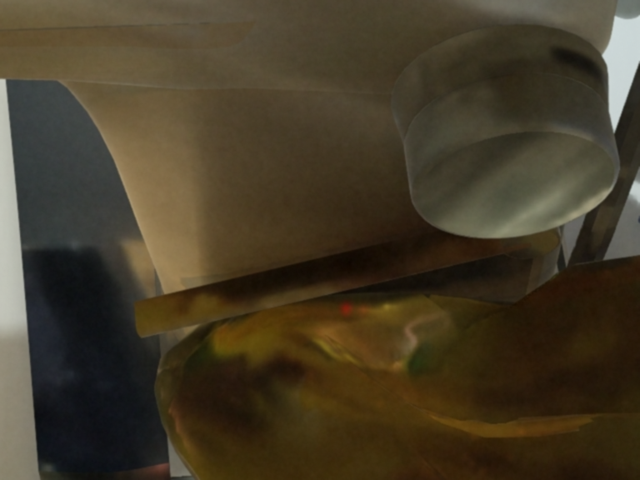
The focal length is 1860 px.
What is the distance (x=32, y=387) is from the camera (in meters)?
0.533

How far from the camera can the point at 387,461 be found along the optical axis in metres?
0.494

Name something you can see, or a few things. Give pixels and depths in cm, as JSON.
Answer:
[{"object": "thin brown bar", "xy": [236, 293], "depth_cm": 49.4}, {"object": "short cylindrical knob", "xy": [547, 131], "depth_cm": 41.7}]

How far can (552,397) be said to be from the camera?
1.639ft

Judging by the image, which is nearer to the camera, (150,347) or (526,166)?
(526,166)

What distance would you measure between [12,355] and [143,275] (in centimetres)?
4.6

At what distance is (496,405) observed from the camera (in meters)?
0.501

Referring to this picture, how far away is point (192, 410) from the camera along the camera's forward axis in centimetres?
51.4

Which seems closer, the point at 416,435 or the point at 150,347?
the point at 416,435

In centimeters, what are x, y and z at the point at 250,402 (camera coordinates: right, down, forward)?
(-1.9, 4.4, 50.6)

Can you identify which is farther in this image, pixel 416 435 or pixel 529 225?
pixel 416 435

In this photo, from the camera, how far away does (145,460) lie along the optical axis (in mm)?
522

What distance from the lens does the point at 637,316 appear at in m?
0.505

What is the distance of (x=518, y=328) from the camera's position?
1.673ft

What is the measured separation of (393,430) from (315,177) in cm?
7.3

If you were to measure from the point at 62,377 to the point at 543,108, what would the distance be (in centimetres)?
18.4

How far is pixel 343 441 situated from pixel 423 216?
8.2 centimetres

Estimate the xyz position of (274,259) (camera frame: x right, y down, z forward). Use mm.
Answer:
(-12, 5, 502)
